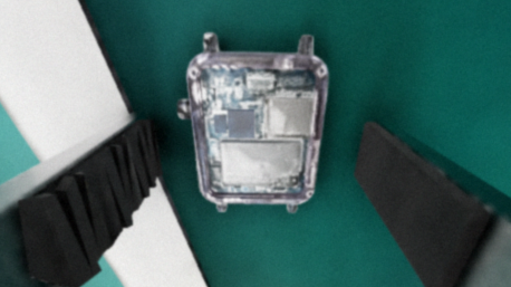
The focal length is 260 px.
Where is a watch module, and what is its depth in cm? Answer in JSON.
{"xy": [263, 114], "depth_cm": 7.9}
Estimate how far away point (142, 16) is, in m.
0.073
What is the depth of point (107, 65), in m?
0.076
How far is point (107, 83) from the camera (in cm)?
7.8
